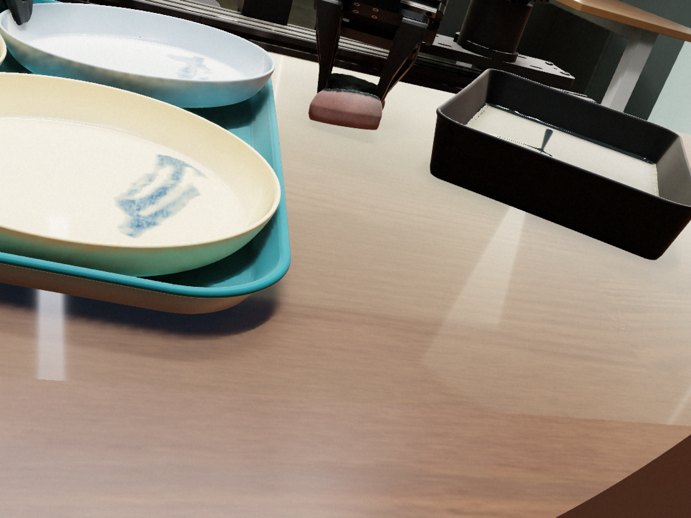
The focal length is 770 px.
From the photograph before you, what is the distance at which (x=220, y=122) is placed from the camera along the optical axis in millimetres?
508

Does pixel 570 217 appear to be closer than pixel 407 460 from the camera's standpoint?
No

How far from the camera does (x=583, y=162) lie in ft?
2.160

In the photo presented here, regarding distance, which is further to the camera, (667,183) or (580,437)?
(667,183)

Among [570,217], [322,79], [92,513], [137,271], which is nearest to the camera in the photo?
[92,513]

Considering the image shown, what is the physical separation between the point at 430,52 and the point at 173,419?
609mm

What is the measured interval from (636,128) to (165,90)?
0.466m

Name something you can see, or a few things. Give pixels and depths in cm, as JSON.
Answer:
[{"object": "sponge", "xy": [359, 97], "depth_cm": 56.2}, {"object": "black tray", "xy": [535, 138], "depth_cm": 68.6}]

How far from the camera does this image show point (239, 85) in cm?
48.6

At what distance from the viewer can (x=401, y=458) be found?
266mm

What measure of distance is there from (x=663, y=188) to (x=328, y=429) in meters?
0.457

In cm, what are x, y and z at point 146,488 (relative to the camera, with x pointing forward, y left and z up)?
(22.1, 5.7, -6.6)

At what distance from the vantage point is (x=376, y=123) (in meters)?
0.570

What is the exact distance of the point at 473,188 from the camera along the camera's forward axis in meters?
0.537

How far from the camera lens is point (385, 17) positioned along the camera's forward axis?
23.49 inches

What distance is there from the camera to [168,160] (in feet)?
1.365

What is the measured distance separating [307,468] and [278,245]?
120mm

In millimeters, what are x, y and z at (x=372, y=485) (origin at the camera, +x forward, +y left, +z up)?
(250, -9, -73)
